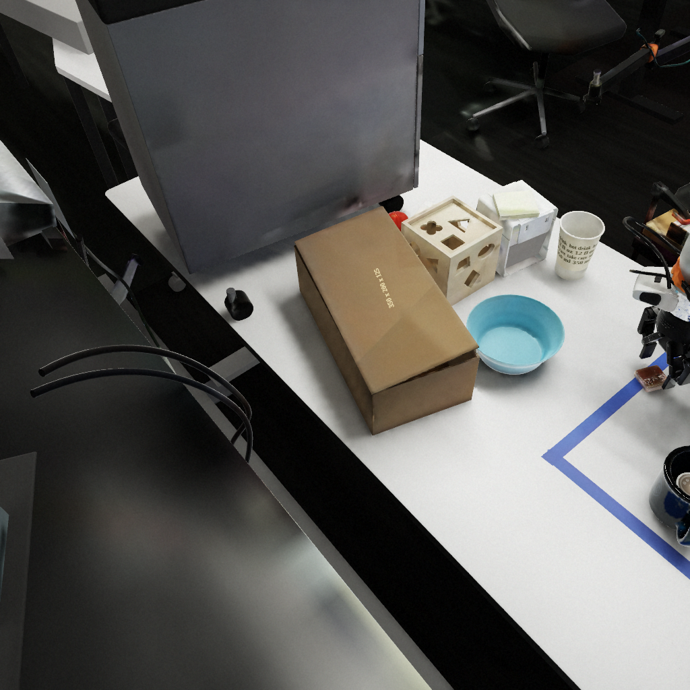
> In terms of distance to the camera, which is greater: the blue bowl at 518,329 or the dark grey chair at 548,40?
dark grey chair
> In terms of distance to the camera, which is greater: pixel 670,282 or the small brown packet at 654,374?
small brown packet at 654,374
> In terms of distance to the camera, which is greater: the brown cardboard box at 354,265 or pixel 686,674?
brown cardboard box at 354,265
